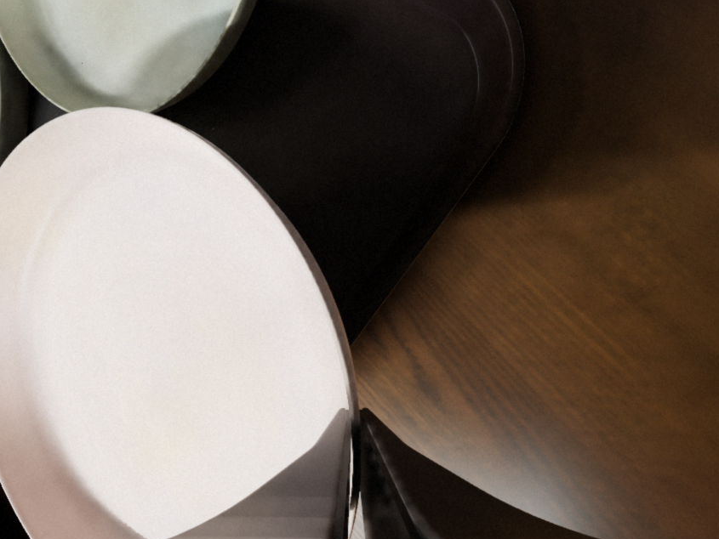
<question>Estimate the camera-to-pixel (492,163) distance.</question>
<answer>Approximately 16.0 cm.</answer>
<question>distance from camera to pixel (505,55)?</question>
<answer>Approximately 14.0 cm.</answer>
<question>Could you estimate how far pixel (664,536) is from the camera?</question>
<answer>Approximately 16.2 cm.</answer>
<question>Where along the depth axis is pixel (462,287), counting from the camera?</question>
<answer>Approximately 17.0 cm.</answer>
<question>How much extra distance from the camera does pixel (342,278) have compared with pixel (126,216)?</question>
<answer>Approximately 3.9 cm.</answer>
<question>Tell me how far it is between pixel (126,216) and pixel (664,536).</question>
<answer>Approximately 24.0 cm.</answer>
